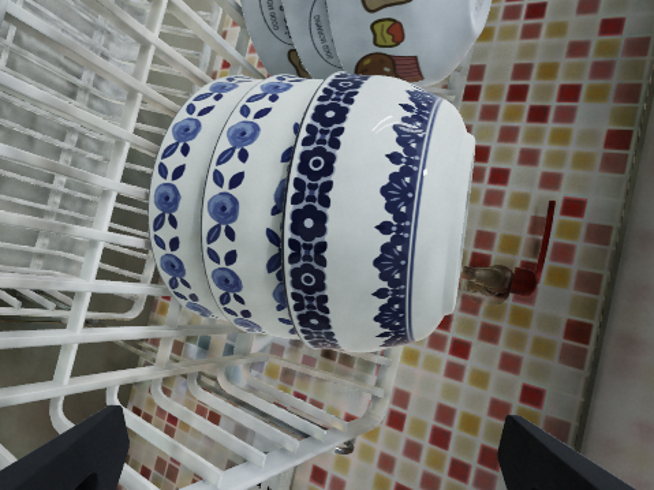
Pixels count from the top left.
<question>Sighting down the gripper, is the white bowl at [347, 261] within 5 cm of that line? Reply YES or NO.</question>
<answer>YES</answer>
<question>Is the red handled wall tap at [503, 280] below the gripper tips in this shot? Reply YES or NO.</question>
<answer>NO</answer>
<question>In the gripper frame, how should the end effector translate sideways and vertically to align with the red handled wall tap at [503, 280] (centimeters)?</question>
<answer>Right: 18 cm / down: 10 cm</answer>
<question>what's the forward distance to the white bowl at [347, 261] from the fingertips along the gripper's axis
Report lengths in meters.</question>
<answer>0.07 m</answer>
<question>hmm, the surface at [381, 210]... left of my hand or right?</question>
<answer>Right</answer>
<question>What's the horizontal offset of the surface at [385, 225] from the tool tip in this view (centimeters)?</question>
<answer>Right: 3 cm</answer>
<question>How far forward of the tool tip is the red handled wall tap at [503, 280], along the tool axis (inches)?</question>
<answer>11 in</answer>
